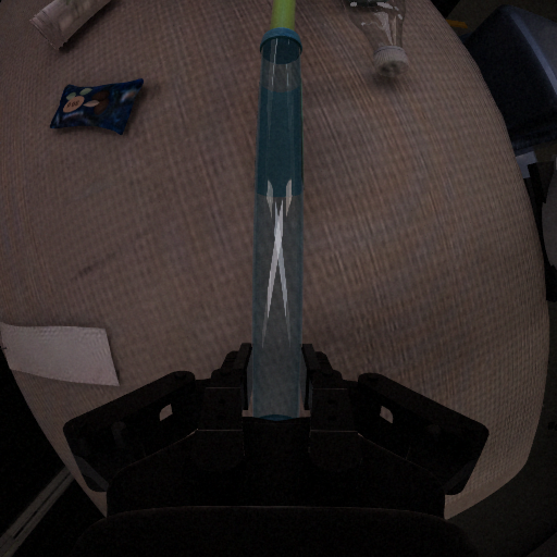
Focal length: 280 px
- Please report the distance between the fingertips and the white paper strip at (57,357). Answer in cm. Tell me briefly.
- Around 27.0 centimeters to the white paper strip at (57,357).
- In this wrist-cam shot, should you move up or down to point straight at the blue snack packet at (73,103)? Tell me briefly.
- Needs to go up.
- Would the gripper still be short of the blue snack packet at (73,103) after advancing 5.7 centimeters in the direction it points? (yes/no)
- yes
- How far laterally do the gripper fingers have to travel to be aligned with the blue snack packet at (73,103)? Answer in cm. Tell me briefly.
- My estimate is 21.1 centimeters to the left.
